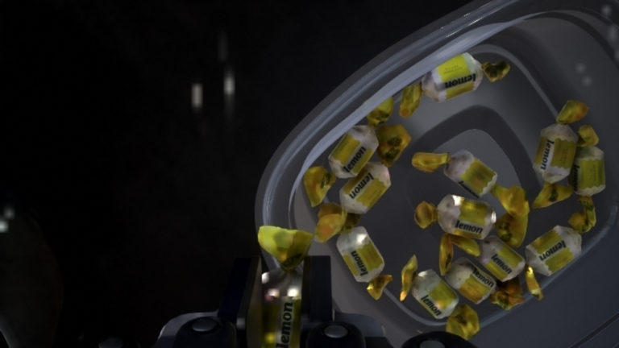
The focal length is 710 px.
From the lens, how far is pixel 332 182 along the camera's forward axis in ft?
1.020

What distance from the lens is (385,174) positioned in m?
0.311

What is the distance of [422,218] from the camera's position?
319mm

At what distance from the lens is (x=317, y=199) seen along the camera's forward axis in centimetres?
30.7

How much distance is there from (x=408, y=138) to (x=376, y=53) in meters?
0.040

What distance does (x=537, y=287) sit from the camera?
327 mm

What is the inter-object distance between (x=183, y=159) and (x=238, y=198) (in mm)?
30

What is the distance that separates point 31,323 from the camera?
222 mm

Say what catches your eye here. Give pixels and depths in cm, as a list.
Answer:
- yellow wrapped sweet (363, 248): 31.6 cm

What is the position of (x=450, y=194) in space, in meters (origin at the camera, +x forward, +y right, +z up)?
(0.326, 0.065, -0.009)

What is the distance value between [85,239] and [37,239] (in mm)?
50

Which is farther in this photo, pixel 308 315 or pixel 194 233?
pixel 194 233

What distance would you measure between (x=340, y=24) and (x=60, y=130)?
0.413 ft

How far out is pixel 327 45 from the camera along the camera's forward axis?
0.995ft

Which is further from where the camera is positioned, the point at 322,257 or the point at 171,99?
the point at 171,99

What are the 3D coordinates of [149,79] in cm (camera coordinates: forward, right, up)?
(29.7, -6.7, 4.0)

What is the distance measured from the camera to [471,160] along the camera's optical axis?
1.026 feet

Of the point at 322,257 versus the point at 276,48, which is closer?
the point at 322,257
